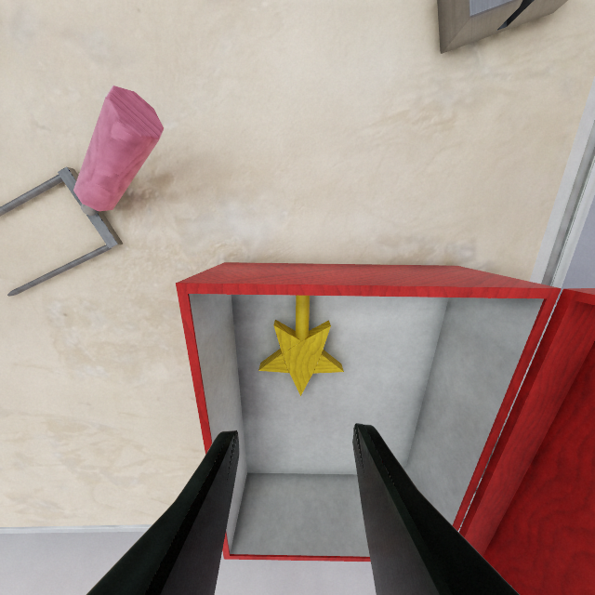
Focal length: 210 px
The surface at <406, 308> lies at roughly 6.2 inches from the camera.
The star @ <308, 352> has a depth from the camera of 6.2 inches.
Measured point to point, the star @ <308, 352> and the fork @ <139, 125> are 6.0 inches apart.
